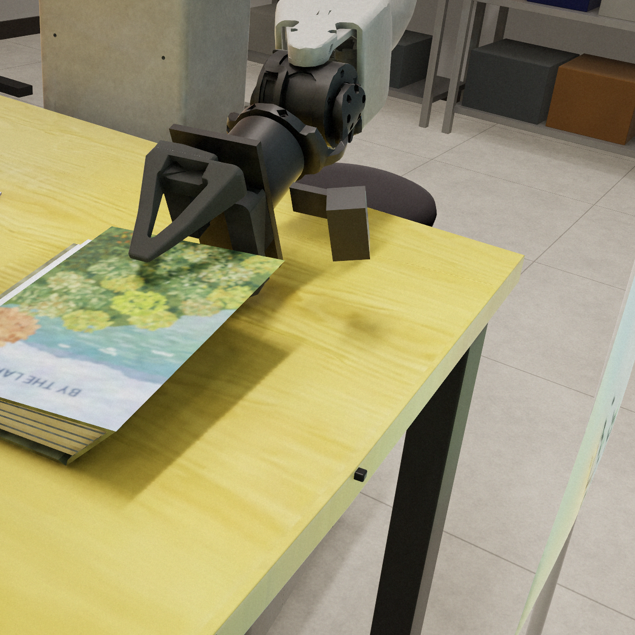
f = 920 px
distance between the point at (x=194, y=330) and the point at (x=106, y=74) (meters) = 0.59
deeper of the point at (x=194, y=330) and the point at (x=355, y=236) = point at (x=355, y=236)
Euclidean distance the point at (x=355, y=236) to the point at (x=217, y=55) (meters) = 0.52
d(the point at (x=47, y=208), the point at (x=196, y=299)) (meters) = 0.27
nearest pick (the point at (x=217, y=55), the point at (x=47, y=208)) = point at (x=47, y=208)
the point at (x=196, y=299) observed depth (meters) = 0.52
distant one of the point at (x=354, y=104), the point at (x=106, y=74) = point at (x=106, y=74)
